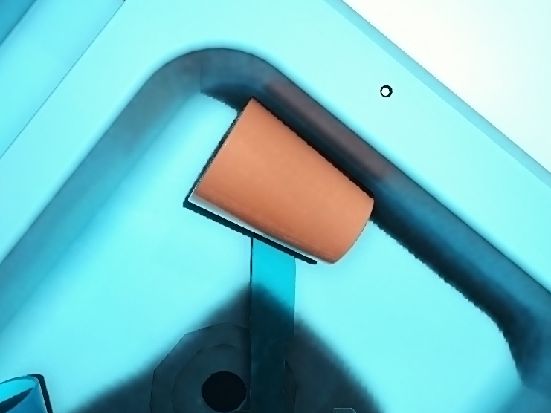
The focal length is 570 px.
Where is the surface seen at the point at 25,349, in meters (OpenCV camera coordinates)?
(-0.094, 0.054, 0.217)

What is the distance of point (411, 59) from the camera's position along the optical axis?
0.508ft

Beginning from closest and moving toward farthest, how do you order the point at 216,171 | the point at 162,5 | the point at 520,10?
the point at 162,5
the point at 216,171
the point at 520,10

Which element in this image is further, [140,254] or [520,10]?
[520,10]

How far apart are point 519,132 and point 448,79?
0.040 metres

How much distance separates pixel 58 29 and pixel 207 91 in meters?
0.053

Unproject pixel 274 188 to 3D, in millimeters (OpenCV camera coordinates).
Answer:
(0, -6, 178)

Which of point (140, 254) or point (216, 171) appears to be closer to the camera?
point (216, 171)

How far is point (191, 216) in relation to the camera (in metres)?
0.215

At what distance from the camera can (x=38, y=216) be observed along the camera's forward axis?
0.156 metres

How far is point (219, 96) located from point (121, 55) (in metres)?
0.061

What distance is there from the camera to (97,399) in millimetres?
220

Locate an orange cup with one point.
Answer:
(281, 174)

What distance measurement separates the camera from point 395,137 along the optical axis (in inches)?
6.05

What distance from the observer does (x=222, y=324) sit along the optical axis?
0.723 feet

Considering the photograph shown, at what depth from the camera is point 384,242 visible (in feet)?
0.709

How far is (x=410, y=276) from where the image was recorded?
217mm

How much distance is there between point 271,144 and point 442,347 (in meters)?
0.106
